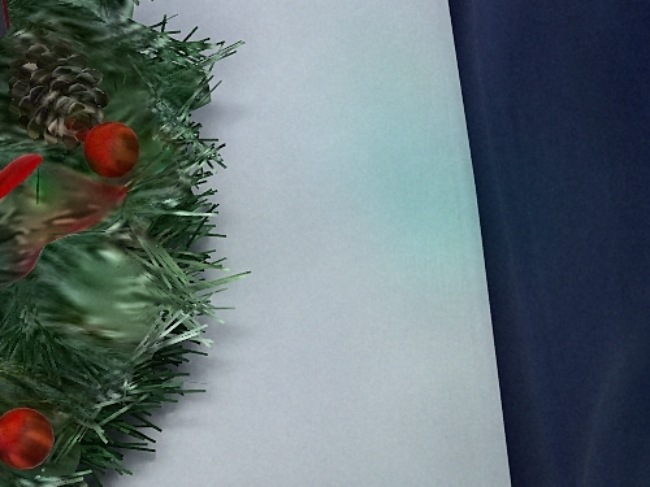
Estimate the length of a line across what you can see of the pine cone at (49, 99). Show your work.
Actual size ≈ 4.0 cm
Edge pixels: (19, 128), (86, 65)
Apparent size = sqrt((86 - 19)^2 + (128 - 65)^2) = 92 px
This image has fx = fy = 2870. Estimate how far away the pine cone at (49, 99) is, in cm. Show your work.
Depth = focal length * actual size / apparent size = 2870 * 4.0 / 92 = 124.8 cm
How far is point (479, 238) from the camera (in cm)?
124.4
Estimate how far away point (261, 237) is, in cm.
123.3
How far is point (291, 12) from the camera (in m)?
1.306
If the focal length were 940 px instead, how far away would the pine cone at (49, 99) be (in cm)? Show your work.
Depth = focal length * actual size / apparent size = 940 * 4.0 / 92 = 40.9 cm
